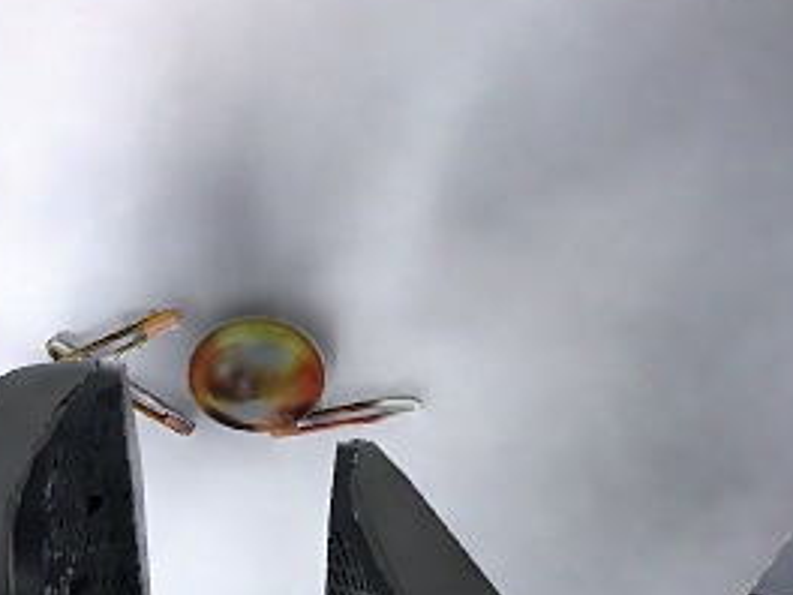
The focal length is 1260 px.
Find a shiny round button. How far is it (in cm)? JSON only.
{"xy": [262, 395], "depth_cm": 17.4}
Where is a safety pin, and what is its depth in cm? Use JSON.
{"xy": [151, 332], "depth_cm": 17.5}
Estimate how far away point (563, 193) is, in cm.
16.5
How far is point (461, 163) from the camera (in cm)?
16.3
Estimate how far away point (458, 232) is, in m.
0.169
